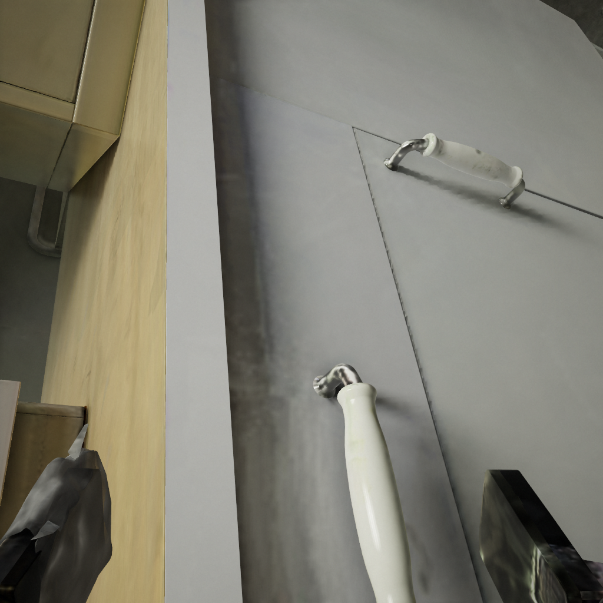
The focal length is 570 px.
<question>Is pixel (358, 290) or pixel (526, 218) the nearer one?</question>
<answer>pixel (358, 290)</answer>
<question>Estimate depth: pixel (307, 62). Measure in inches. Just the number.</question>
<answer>19.0</answer>
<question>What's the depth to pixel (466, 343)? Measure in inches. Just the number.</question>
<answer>14.5</answer>
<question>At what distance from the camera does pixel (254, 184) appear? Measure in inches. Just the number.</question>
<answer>14.0</answer>
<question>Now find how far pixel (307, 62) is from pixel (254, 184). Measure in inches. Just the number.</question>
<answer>7.3</answer>
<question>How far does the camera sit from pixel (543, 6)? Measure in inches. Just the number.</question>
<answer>40.2</answer>
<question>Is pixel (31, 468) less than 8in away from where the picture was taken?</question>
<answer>No.</answer>
